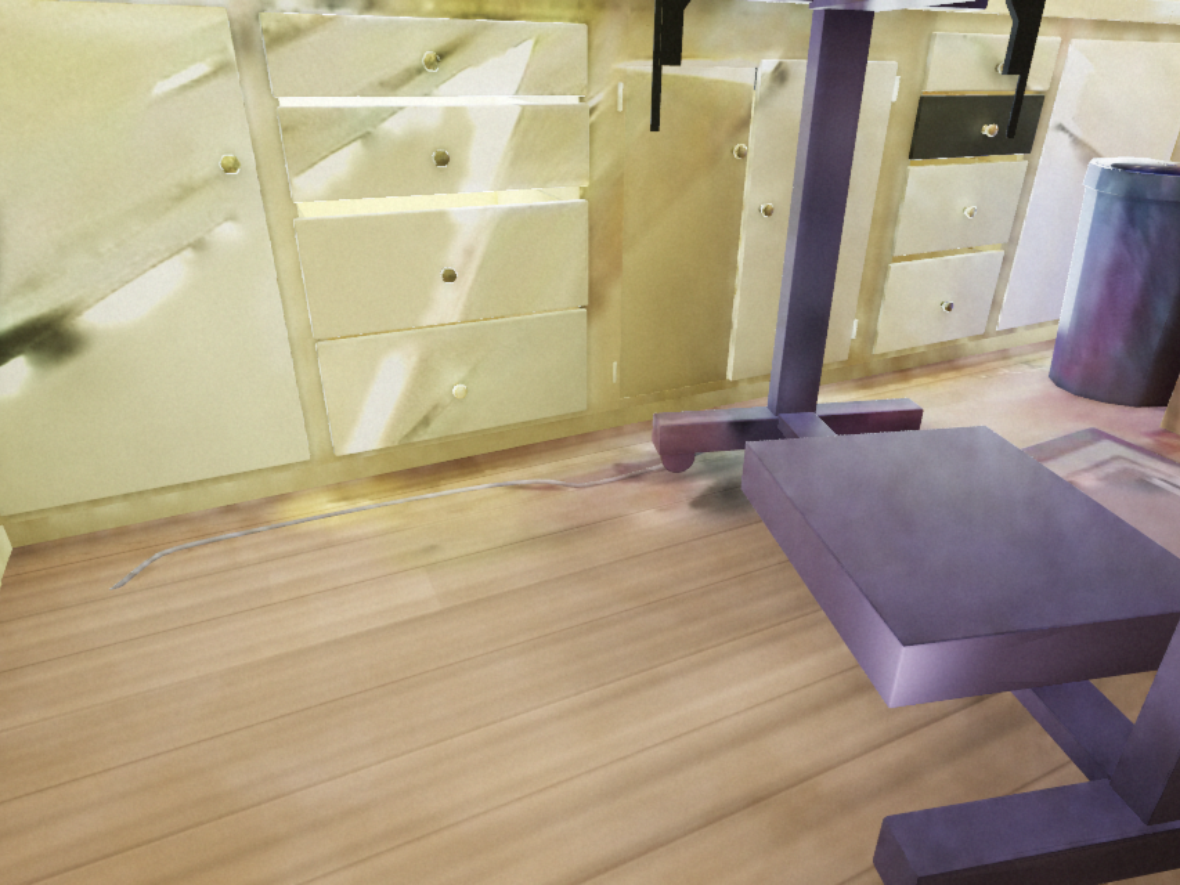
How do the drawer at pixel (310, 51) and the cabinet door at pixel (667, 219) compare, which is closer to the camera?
The drawer
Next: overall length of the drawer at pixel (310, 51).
1.7 feet
